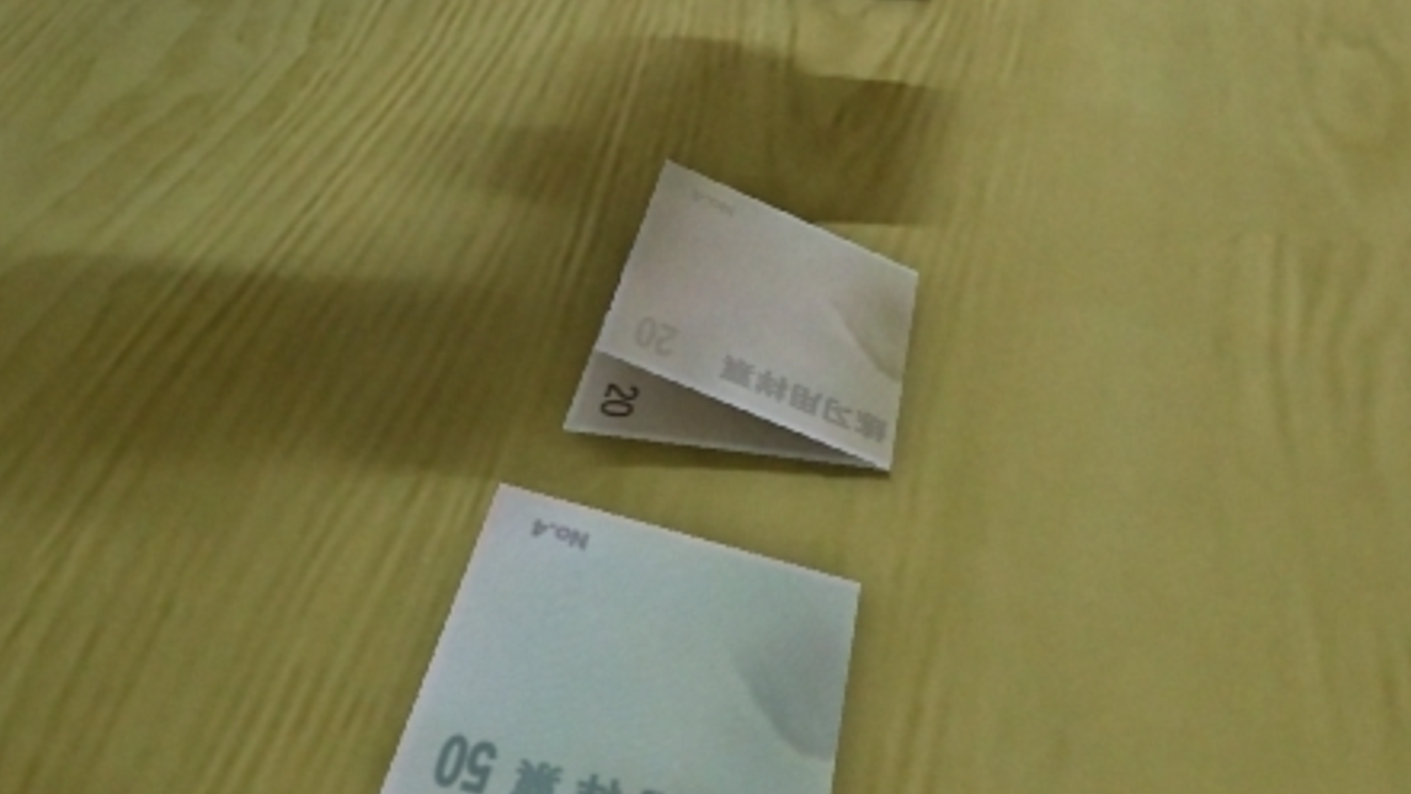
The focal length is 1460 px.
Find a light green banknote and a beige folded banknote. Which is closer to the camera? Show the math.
Light green banknote: at (590, 760), depth ≈ 24.8 cm
Beige folded banknote: at (772, 305), depth ≈ 33.3 cm
Depths: 24.8 < 33.3
Closer to the camera: light green banknote
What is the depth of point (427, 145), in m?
0.393
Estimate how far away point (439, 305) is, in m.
0.347
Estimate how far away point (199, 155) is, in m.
0.383
